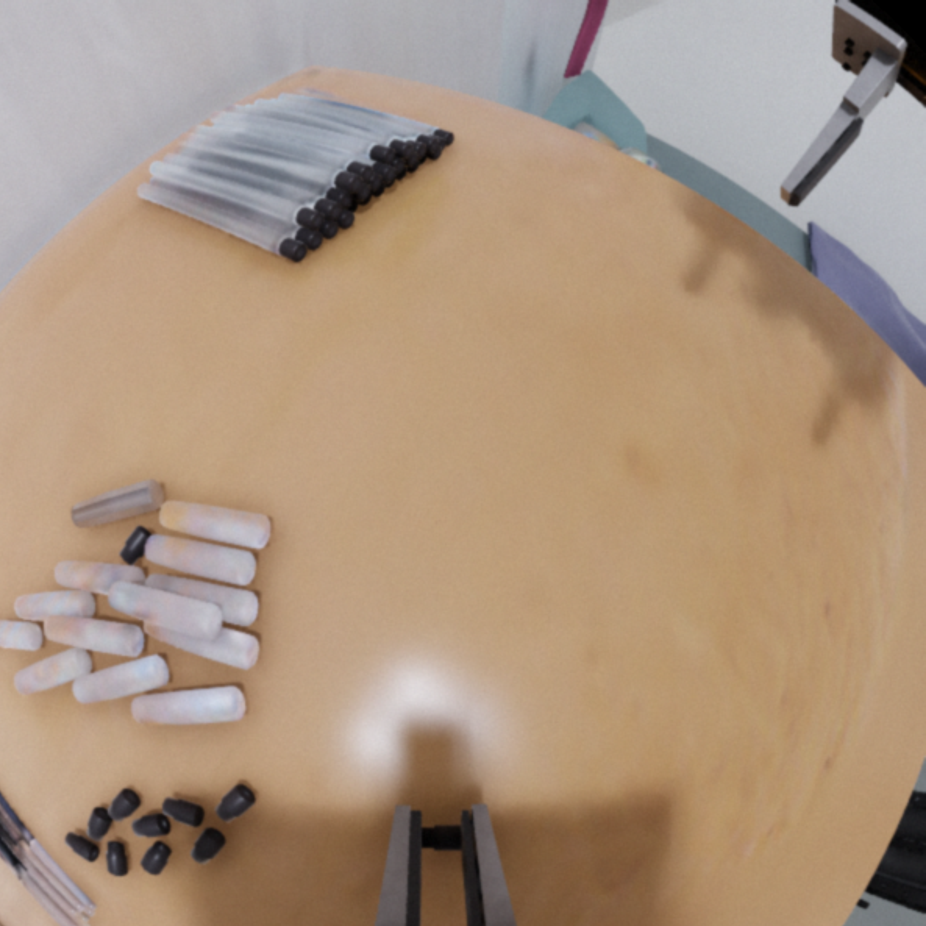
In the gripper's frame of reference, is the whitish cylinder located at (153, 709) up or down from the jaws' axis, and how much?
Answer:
Up 25 millimetres.
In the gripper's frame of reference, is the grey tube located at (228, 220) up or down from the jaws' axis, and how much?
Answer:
Up 212 millimetres.
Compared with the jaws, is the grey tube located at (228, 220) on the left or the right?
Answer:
Left.
